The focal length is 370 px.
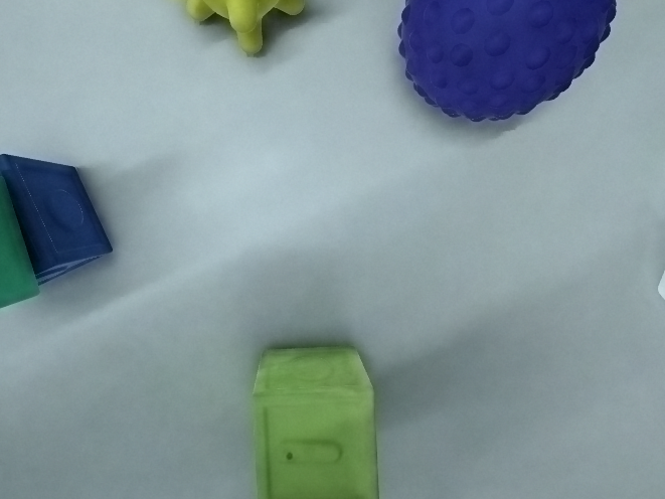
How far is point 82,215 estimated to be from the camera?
189mm

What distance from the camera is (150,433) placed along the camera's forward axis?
22.0 centimetres

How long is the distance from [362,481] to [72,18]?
0.929 feet

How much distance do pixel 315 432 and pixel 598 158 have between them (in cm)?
21.6

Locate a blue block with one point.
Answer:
(77, 235)

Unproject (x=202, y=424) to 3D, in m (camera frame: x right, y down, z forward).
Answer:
(-0.077, 0.100, 0.223)

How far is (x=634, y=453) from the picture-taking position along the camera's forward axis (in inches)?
9.88

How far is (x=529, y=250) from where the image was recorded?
0.756 ft

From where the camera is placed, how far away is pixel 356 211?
0.714 feet

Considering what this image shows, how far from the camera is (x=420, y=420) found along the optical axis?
236 mm

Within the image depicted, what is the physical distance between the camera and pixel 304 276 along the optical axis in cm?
21.9

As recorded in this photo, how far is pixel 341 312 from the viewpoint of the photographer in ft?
0.733

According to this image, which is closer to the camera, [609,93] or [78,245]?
[78,245]

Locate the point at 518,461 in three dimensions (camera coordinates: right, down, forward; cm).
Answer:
(10.6, 12.1, 24.5)

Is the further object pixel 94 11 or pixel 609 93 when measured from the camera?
pixel 609 93

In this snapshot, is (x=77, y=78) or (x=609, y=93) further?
(x=609, y=93)

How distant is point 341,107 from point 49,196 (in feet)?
0.519

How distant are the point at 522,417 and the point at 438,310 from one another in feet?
0.262

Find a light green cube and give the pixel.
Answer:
[322,456]
